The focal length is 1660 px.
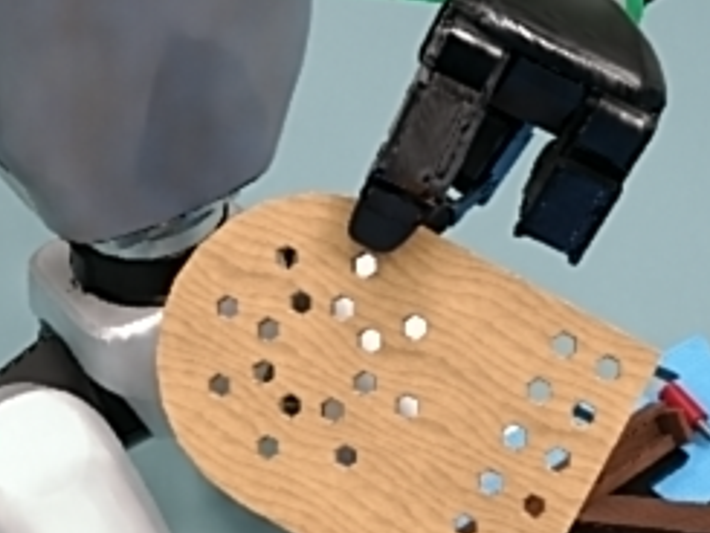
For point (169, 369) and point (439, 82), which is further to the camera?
point (169, 369)

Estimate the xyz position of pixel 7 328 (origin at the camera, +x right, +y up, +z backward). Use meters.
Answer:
(-0.300, -0.054, -1.427)

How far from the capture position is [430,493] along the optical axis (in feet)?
2.005

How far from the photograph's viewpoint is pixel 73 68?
0.761m

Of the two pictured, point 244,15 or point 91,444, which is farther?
point 91,444

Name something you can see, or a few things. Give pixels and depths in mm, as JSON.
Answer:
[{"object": "board", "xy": [421, 511], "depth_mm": 611}]

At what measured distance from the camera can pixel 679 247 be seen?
5.004ft

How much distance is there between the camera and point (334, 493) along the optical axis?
0.617 meters

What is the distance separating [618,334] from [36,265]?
1.443ft

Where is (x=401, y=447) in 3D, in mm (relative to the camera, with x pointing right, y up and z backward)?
(17, -67, -614)

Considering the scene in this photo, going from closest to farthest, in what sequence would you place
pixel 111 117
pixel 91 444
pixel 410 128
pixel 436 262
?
pixel 410 128 < pixel 436 262 < pixel 111 117 < pixel 91 444

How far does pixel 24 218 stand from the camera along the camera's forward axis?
1532 millimetres

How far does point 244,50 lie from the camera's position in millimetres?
816

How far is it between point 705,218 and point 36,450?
851 mm

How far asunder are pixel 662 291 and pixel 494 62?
944mm

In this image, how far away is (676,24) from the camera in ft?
5.859

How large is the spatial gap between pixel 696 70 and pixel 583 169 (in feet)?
3.884

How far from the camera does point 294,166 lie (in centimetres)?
159.7
